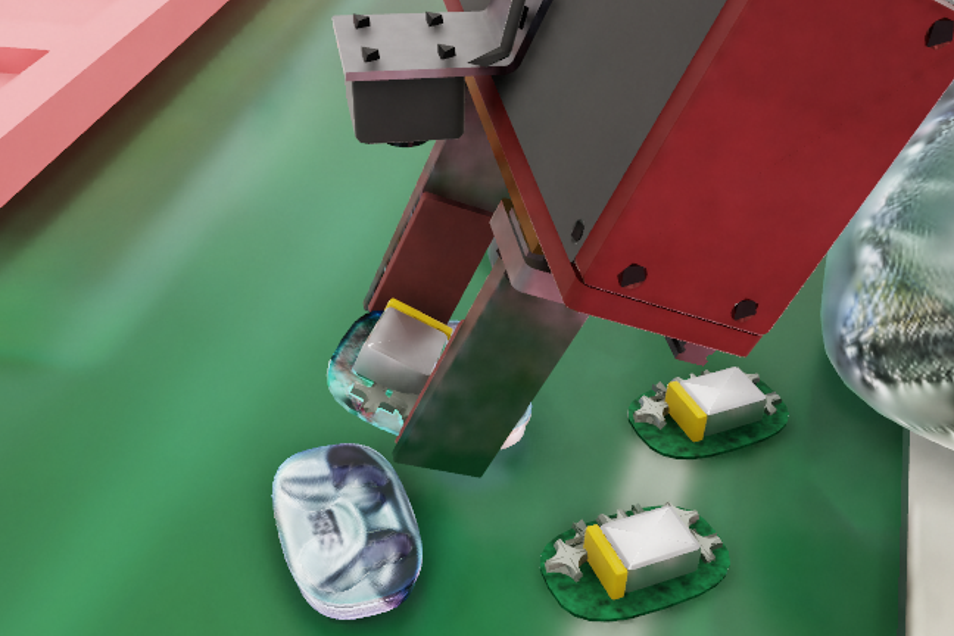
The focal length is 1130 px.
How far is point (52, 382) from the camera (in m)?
0.355
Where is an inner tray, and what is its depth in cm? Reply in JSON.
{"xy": [318, 514], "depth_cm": 30.8}
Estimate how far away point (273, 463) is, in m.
0.336
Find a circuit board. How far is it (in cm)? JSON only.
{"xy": [624, 576], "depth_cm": 30.0}
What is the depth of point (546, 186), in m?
0.217
